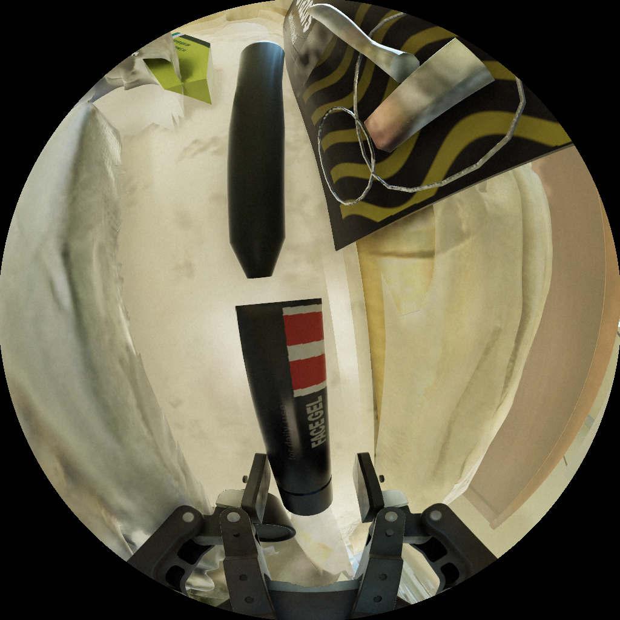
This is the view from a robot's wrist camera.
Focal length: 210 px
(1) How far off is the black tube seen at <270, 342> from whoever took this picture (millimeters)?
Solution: 83 millimetres
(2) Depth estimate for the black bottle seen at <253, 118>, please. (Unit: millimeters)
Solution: 56 millimetres
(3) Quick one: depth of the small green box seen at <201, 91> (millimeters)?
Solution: 55 millimetres
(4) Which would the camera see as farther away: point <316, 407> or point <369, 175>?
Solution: Point <316, 407>
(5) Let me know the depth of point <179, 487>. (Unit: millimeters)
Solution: 61 millimetres
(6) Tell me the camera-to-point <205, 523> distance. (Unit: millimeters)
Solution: 50 millimetres
